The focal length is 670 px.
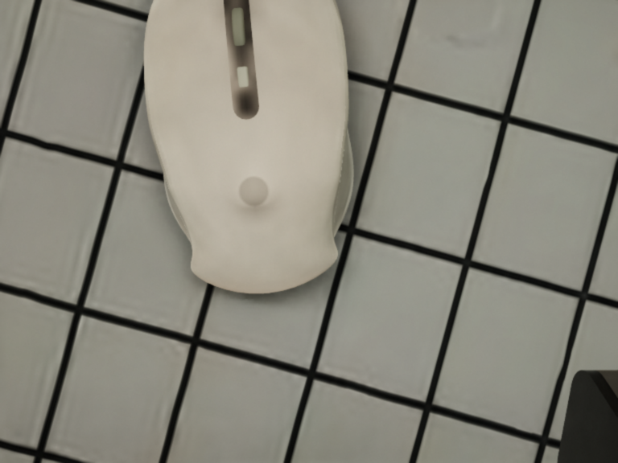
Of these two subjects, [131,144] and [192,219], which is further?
[131,144]

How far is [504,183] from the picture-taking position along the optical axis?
0.212m

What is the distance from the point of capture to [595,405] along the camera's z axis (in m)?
0.084

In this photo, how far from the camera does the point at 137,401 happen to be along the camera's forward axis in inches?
8.35

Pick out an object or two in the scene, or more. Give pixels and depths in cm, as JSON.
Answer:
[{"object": "white mouse", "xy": [252, 145], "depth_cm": 17.9}]

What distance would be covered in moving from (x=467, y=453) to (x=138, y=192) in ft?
0.435

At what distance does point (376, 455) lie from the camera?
0.694 ft

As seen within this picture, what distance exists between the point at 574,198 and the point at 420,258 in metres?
0.052

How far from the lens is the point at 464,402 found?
0.212 m

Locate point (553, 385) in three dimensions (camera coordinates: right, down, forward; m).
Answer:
(0.077, 0.049, 0.212)

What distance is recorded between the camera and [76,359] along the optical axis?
0.695 feet

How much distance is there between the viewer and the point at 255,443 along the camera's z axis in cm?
21.2

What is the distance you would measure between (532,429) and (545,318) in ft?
0.116

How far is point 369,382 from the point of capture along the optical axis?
21.2 centimetres

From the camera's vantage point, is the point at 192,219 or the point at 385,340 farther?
the point at 385,340

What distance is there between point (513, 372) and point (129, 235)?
0.423 ft

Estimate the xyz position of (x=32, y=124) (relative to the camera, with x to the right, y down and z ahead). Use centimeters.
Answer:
(-8.7, -3.4, 21.2)
